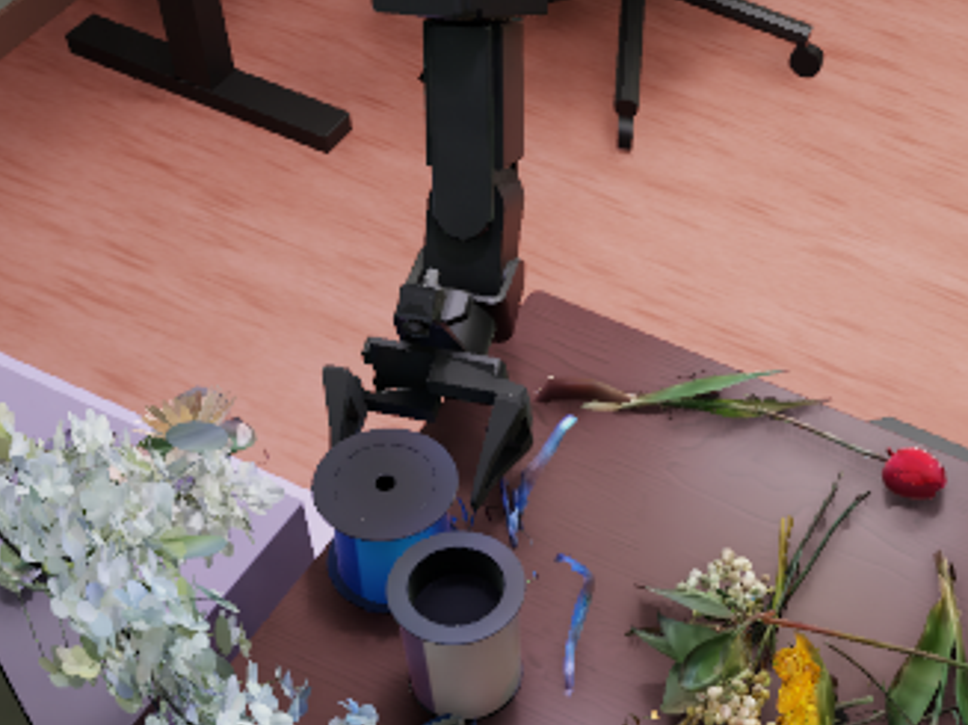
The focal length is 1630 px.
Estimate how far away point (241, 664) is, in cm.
110.1
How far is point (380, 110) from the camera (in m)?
2.636
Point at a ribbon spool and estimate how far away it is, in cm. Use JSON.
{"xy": [451, 661], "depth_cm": 102.4}
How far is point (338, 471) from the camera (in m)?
1.097
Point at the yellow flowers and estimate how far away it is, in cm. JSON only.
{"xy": [797, 661], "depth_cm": 106.9}
